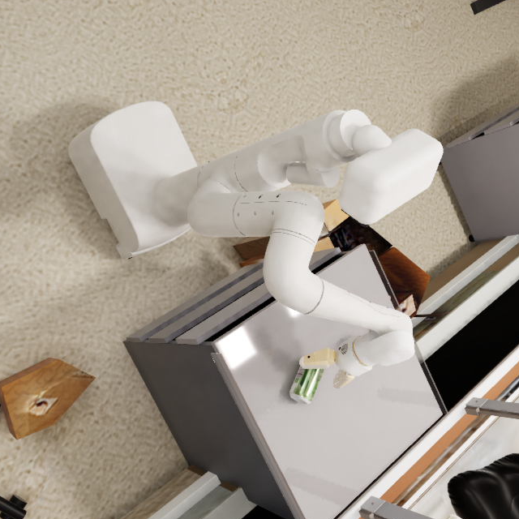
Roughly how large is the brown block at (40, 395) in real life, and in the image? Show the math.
Physical span ≈ 30.9 cm
Endpoints: (4, 413), (88, 373)
Span in the image = √((88 − 4)² + (413 − 373)²) = 93 px
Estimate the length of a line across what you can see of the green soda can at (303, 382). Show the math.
Physical span ≈ 6.4 cm
Endpoints: (295, 379), (317, 387)
Span in the image = √((317 − 295)² + (387 − 379)²) = 23 px
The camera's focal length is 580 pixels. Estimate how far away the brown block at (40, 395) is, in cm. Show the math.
Depth = focal length × physical span / span in the image = 580 × 30.9 / 93 = 192.7 cm
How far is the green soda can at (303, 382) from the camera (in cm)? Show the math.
Depth = focal length × physical span / span in the image = 580 × 6.4 / 23 = 161.4 cm
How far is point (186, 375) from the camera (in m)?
1.847
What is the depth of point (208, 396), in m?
1.778
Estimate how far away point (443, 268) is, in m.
3.187
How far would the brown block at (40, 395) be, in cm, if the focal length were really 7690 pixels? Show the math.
Depth = focal length × physical span / span in the image = 7690 × 30.9 / 93 = 2555.1 cm
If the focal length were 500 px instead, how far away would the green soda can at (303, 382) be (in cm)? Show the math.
Depth = focal length × physical span / span in the image = 500 × 6.4 / 23 = 139.1 cm
